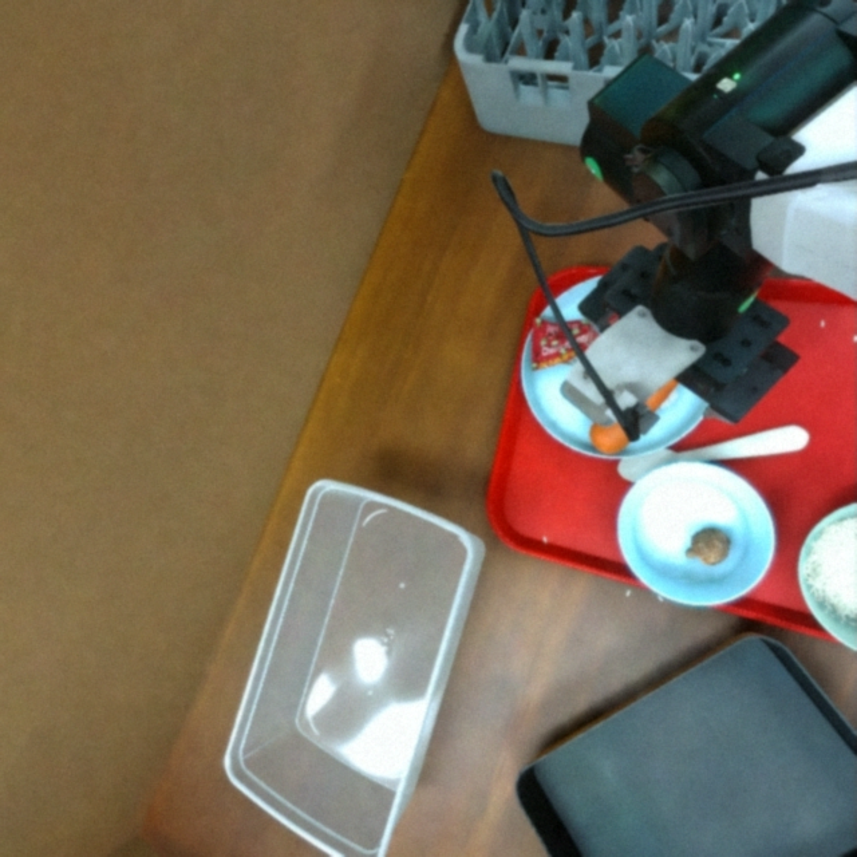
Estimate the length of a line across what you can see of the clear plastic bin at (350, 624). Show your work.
Physical span ≈ 19.1 cm
Edges: (260, 645), (441, 701)
Span in the image = sqrt((441 - 260)^2 + (701 - 645)^2) = 189 px
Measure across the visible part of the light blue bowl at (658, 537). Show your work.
Physical span ≈ 12.1 cm
Edges: (695, 462), (695, 604)
Span in the image = 604 - 462 = 142 px
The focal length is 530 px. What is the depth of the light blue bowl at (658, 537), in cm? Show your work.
Depth = focal length * physical span / span in the image = 530 * 12.1 / 142 = 45.2 cm
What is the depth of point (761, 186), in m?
0.181
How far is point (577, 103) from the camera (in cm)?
53.3
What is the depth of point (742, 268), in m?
0.277
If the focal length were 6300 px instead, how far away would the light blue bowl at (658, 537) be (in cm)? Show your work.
Depth = focal length * physical span / span in the image = 6300 * 12.1 / 142 = 536.8 cm
